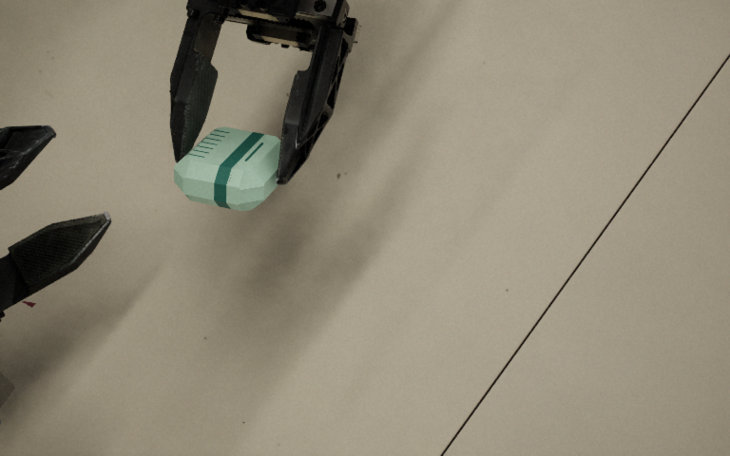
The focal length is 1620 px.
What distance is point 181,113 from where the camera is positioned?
0.769m

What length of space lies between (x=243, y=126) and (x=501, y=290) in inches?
6.78

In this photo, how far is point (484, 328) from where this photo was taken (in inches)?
35.01

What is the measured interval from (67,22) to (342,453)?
0.965ft

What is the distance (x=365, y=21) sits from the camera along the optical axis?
36.87 inches

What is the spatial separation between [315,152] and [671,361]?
0.230 metres

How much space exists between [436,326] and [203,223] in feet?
0.463

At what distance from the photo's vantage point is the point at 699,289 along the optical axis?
899 millimetres

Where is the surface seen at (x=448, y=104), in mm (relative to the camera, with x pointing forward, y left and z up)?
(924, -48, 71)

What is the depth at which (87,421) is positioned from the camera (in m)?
0.867

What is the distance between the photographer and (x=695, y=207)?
2.992ft

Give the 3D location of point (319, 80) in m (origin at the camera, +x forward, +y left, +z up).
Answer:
(0.762, 0.021, 0.070)

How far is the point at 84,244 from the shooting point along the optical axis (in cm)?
81.2

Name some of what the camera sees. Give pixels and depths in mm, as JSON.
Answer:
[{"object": "mint green earbud case", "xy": [255, 156], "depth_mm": 763}]

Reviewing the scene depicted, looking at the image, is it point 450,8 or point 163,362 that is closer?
point 163,362

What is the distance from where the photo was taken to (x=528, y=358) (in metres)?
0.885

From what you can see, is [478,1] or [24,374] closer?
[24,374]

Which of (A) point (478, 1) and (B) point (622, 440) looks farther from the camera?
(A) point (478, 1)
